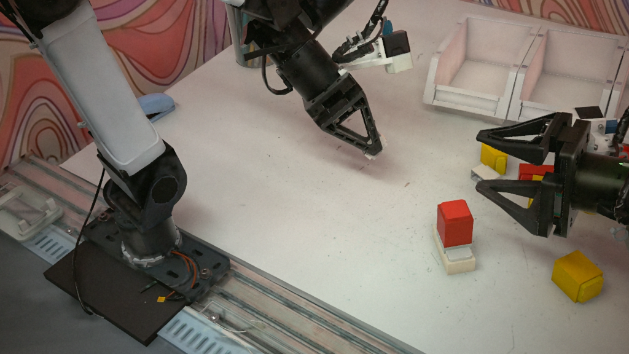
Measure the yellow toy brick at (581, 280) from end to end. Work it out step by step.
Physical size ≈ 5.5 cm
Opposite edges: (558, 258), (597, 295)
Size in the image = √((597 - 558)² + (295 - 258)²) = 54 px
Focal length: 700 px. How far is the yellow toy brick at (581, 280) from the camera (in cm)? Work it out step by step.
Depth = focal length × physical size / size in the image = 700 × 5.5 / 54 = 71.3 cm
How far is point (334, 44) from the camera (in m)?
1.195
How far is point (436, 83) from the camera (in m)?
1.006
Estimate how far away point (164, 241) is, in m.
0.812
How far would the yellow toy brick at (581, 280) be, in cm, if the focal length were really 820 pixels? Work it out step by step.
Depth = focal length × physical size / size in the image = 820 × 5.5 / 54 = 83.5 cm
